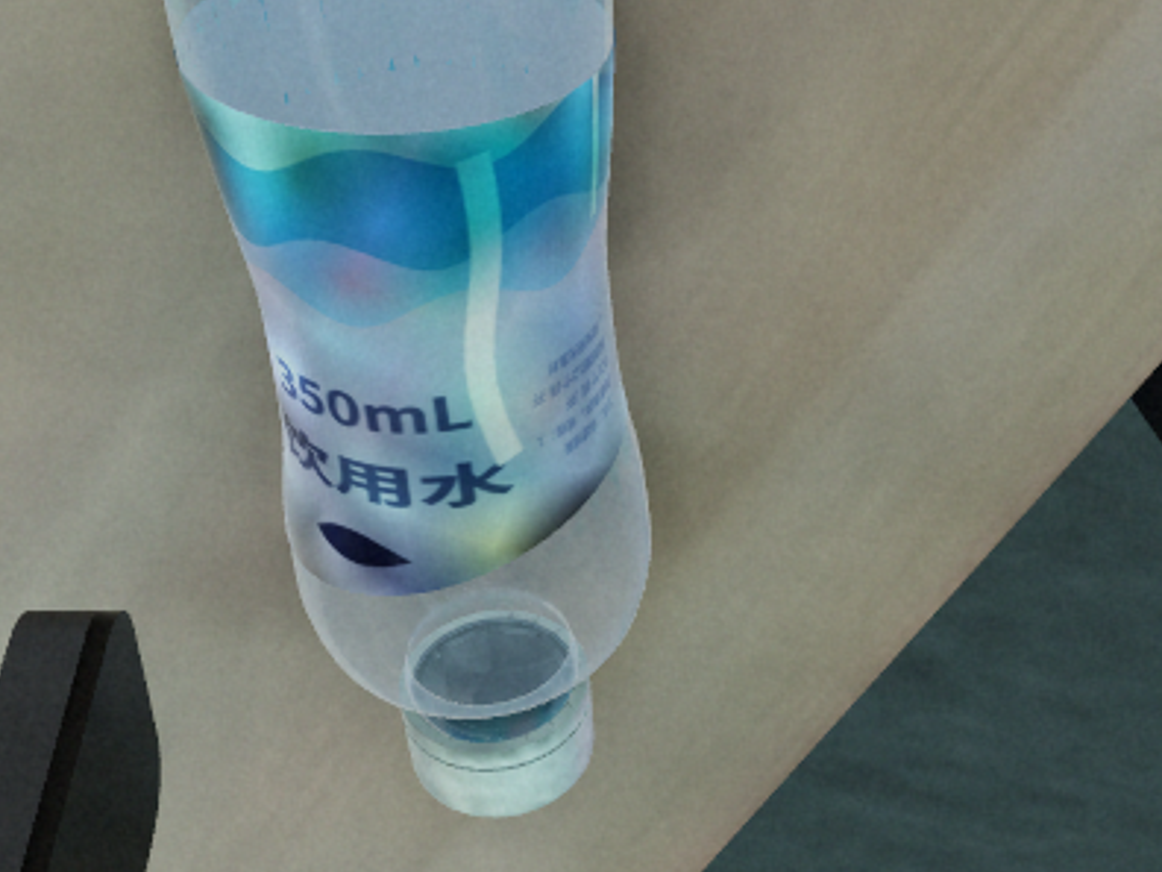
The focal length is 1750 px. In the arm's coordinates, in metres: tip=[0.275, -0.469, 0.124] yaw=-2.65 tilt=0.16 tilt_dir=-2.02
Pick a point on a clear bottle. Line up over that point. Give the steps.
Clear bottle: at (441, 118)
Where the gripper would land: (561, 77)
Offset right in the picture: about -0.015 m
Offset up in the picture: about 0.000 m
Picture right, in the arm's axes = (cos(yaw), sin(yaw)) = (cos(-2.65), sin(-2.65)) = (-0.882, -0.472)
Picture up, in the arm's axes = (-sin(yaw), cos(yaw)) = (0.472, -0.882)
Move = offset right * picture right + offset up * picture up = -0.015 * (-0.882, -0.472) + 0.000 * (0.472, -0.882) = (0.013, 0.007) m
Goal = tip + move = (0.275, -0.469) + (0.013, 0.007) = (0.288, -0.462) m
Length of the move = sqrt(0.013^2 + 0.007^2) = 0.015 m
Lined up to begin with (within 0.02 m)? 0.015 < 0.02, so yes
